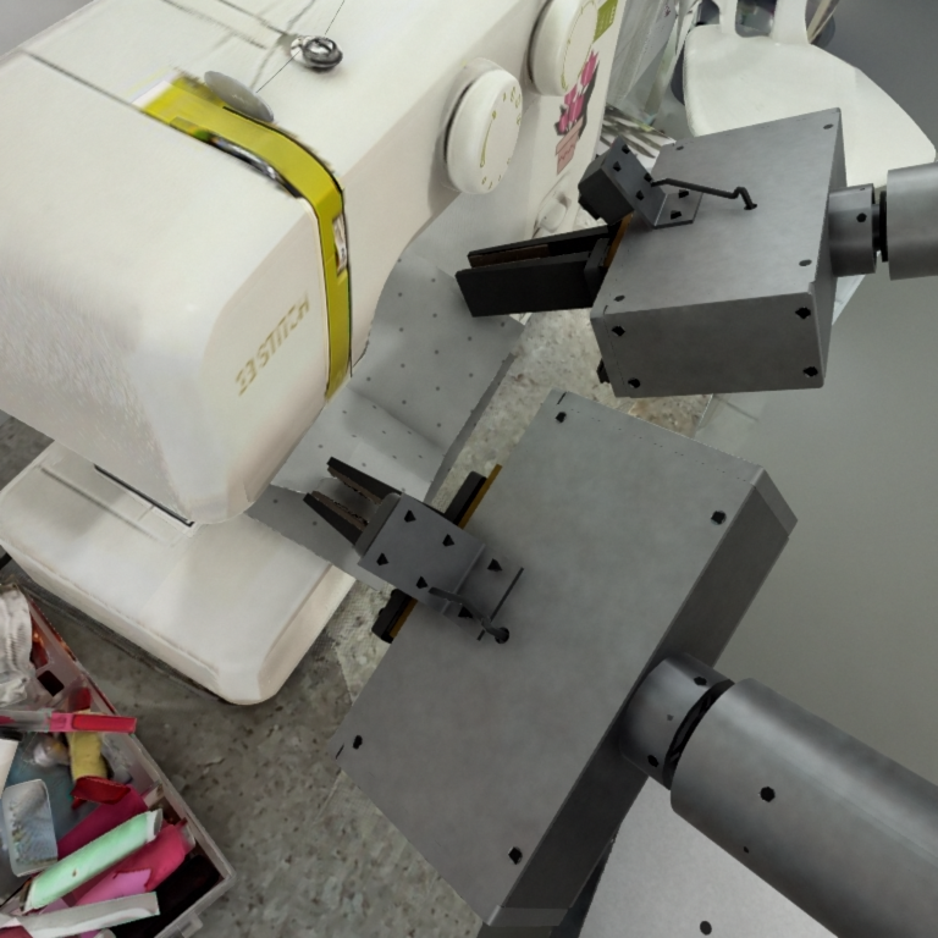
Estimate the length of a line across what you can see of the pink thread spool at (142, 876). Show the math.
Actual size: about 1.8 cm
Opposite edges: (127, 858), (153, 889)
Size in the image = sqrt((153 - 127)^2 + (889 - 858)^2) = 40 px
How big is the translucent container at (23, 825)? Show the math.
Actual size: about 3.7 cm
Opposite edges: (21, 783), (36, 871)
Size in the image = sqrt((36 - 21)^2 + (871 - 783)^2) = 89 px
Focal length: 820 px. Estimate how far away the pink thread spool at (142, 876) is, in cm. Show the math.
Distance from the camera = focal length * actual size / size in the image = 820 * 1.8 / 40 = 36.9 cm
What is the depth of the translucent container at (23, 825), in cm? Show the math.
Distance from the camera = focal length * actual size / size in the image = 820 * 3.7 / 89 = 34.1 cm
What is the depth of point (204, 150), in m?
0.239
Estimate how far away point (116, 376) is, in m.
0.230
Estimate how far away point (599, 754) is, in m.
0.230
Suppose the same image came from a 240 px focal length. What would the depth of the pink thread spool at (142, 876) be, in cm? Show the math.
Distance from the camera = focal length * actual size / size in the image = 240 * 1.8 / 40 = 10.8 cm
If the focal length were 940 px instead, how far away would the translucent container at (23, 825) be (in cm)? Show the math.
Distance from the camera = focal length * actual size / size in the image = 940 * 3.7 / 89 = 39.1 cm
